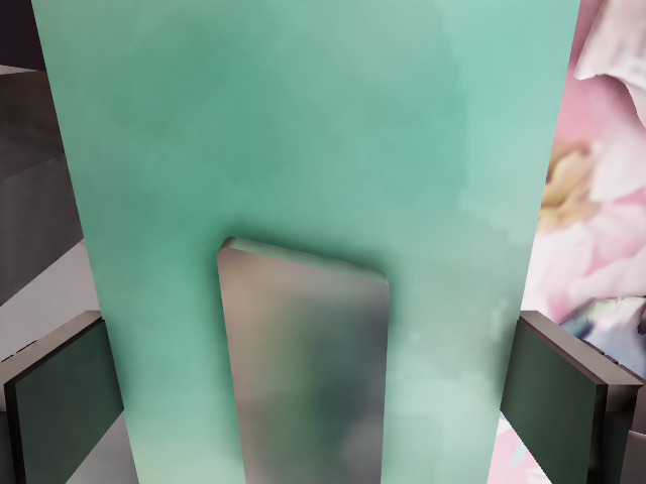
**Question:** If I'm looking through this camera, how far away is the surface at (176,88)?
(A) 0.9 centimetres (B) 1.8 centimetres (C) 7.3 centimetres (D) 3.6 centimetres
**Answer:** C

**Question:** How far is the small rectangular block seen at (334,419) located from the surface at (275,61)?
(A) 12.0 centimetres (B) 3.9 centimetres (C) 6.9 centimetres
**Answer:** C

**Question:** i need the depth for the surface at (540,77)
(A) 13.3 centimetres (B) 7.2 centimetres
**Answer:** B

